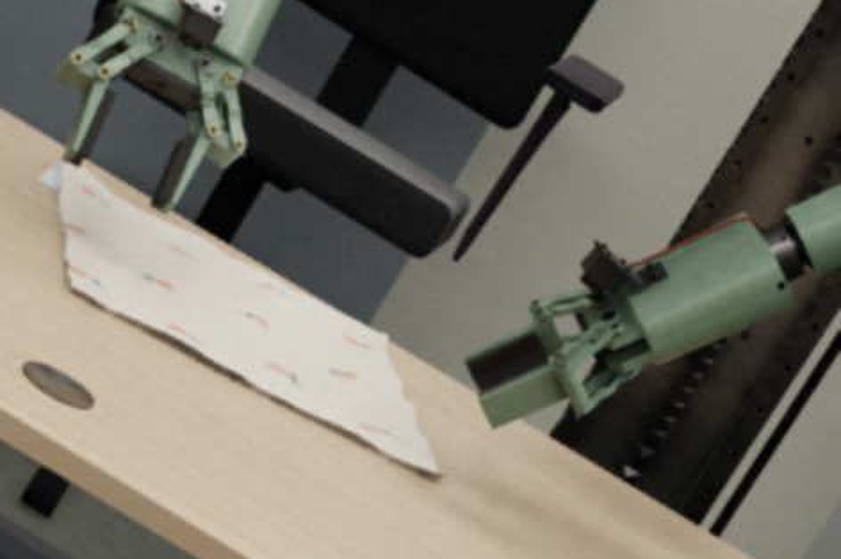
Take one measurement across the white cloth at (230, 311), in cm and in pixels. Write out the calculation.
Physical span ~ 27.4 cm
Edge pixels: (60, 218), (415, 414)
Span in the image = sqrt((415 - 60)**2 + (414 - 218)**2) = 406 px
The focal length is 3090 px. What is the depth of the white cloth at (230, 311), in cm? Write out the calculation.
Distance = focal length * physical span / span in the image = 3090 * 27.4 / 406 = 208.5 cm
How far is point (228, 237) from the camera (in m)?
3.813
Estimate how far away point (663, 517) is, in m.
2.211
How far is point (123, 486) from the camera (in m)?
1.684
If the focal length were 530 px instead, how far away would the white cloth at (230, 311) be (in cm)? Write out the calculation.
Distance = focal length * physical span / span in the image = 530 * 27.4 / 406 = 35.8 cm
